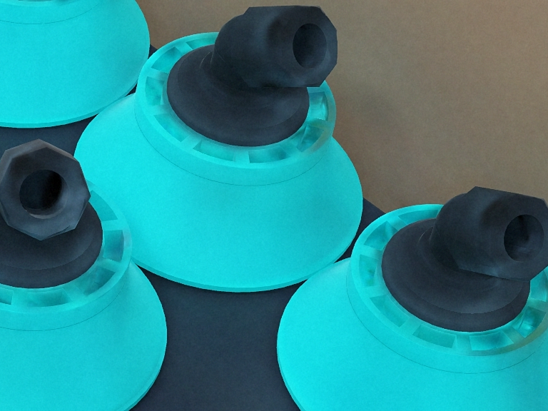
i need the depth for the surface at [282, 276]
(in mm)
Approx. 588 millimetres
Give me the range from the camera to the surface at [113, 31]. (in mm)
Approx. 620 millimetres
What distance is the surface at [207, 155] from the camera at (mm)?
Approx. 581 millimetres
